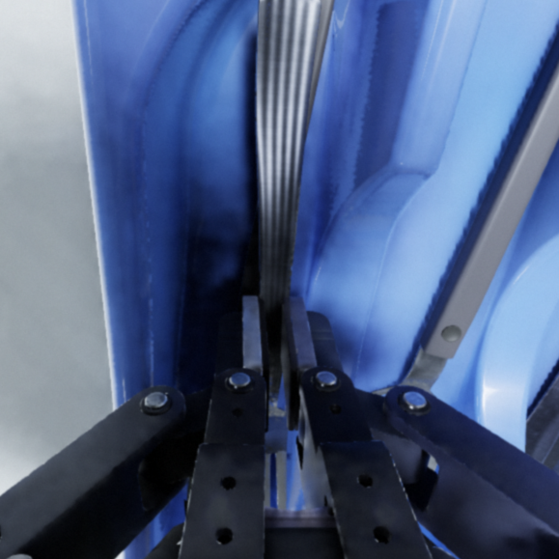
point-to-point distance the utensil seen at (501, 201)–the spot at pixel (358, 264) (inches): 2
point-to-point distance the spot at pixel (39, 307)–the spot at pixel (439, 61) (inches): 6
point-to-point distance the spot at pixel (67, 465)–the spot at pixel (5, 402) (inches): 5
